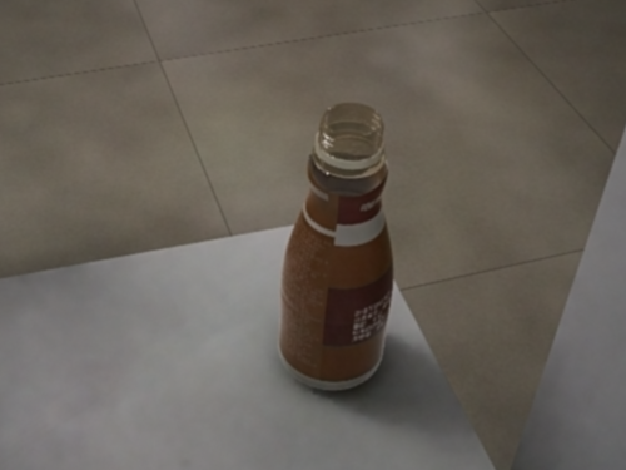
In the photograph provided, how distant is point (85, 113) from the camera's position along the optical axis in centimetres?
196.1

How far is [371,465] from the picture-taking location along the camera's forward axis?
492 mm

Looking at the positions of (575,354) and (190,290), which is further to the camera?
(190,290)

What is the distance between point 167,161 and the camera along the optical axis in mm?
1860

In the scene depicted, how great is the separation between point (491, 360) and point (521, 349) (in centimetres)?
5.8

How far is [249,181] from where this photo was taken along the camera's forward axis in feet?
5.994

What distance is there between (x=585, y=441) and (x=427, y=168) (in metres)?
1.460

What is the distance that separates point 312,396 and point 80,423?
0.124 meters

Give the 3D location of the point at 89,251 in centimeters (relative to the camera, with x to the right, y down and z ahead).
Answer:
(-39.0, 2.8, 166.6)

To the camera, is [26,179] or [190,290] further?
[26,179]

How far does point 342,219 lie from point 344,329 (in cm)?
6.5

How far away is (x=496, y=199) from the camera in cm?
182.0

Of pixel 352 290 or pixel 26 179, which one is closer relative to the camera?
pixel 352 290

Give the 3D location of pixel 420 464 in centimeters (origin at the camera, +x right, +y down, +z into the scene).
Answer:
(5.5, 11.8, 49.4)

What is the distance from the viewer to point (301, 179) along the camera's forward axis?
6.027 ft

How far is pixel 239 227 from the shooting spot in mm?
1730

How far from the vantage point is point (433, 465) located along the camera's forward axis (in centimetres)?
49.4
